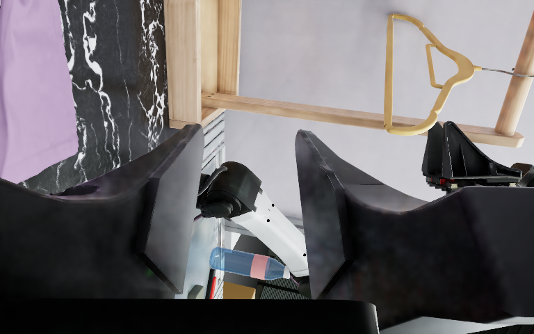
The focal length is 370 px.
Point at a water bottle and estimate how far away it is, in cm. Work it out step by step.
Pixel: (250, 265)
Edge pixels: (248, 276), (252, 253)
Apparent size = sqrt((252 - 248)^2 + (276 - 253)^2) = 23 px
Physical size ≈ 5.8 cm
Depth = focal length * physical size / apparent size = 370 * 5.8 / 23 = 93.3 cm
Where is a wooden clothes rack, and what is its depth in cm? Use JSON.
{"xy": [204, 62], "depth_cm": 73.0}
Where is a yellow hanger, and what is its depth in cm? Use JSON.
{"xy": [466, 71], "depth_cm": 58.5}
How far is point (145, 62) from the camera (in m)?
0.537
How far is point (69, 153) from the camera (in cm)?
40.3
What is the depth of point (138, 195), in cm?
8.2
